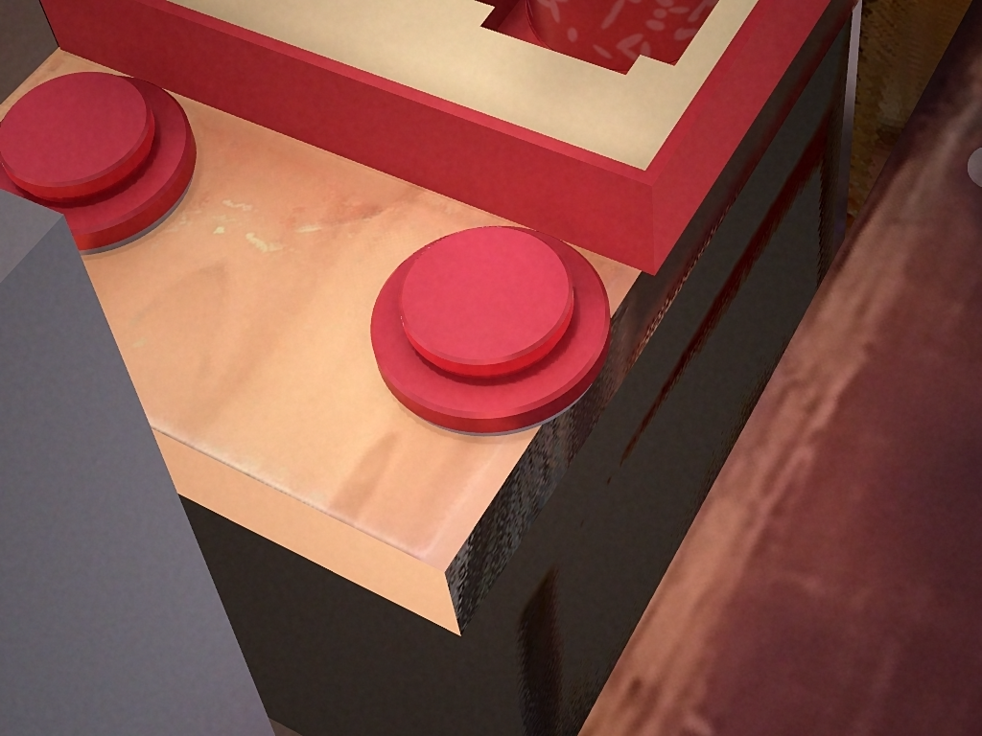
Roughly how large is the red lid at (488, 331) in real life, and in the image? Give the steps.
True size ≈ 9.5 cm
Opposite edges: (370, 331), (610, 331)
Apparent size = 610 − 370 = 240 px
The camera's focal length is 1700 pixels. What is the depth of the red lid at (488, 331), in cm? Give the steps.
Depth = focal length × true size / apparent size = 1700 × 9.5 / 240 = 67.3 cm
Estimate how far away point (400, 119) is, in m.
0.706
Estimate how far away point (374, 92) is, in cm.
70.1
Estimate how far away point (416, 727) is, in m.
0.923
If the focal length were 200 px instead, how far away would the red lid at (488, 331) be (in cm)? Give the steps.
Depth = focal length × true size / apparent size = 200 × 9.5 / 240 = 7.9 cm
